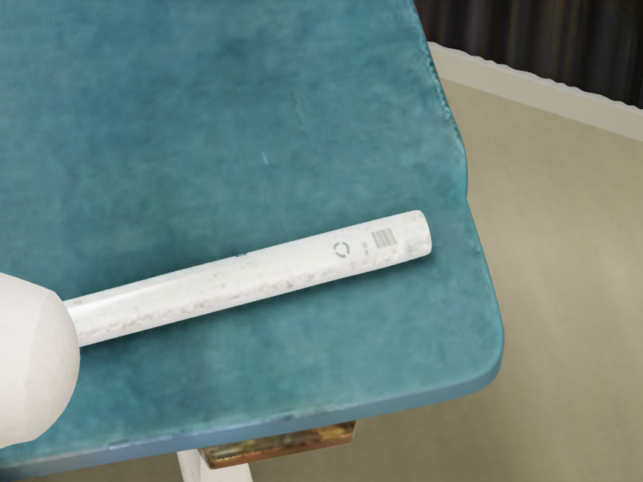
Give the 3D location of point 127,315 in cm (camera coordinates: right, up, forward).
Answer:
(-14.8, -5.7, 200.6)

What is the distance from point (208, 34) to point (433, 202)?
0.255 m

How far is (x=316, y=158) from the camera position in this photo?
2.136 m

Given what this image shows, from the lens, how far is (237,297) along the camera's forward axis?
202.7 cm

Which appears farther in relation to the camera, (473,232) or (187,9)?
(187,9)

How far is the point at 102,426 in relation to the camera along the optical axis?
1.987 meters

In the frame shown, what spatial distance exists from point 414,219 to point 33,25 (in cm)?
39.3

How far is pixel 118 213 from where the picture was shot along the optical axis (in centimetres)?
210.3

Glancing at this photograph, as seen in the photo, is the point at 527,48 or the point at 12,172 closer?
the point at 12,172

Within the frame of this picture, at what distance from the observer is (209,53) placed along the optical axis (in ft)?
7.217

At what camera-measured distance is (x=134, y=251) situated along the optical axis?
2.081 meters

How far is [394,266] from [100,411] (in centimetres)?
26.3

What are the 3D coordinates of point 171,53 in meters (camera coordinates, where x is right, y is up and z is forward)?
(-0.126, 0.158, 2.200)

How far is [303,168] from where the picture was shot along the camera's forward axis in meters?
2.130

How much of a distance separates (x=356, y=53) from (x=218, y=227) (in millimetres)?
211

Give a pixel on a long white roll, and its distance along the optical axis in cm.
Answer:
(90, 326), 200.1 cm

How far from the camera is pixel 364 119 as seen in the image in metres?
2.160

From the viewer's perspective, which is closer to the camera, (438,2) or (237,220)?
(237,220)
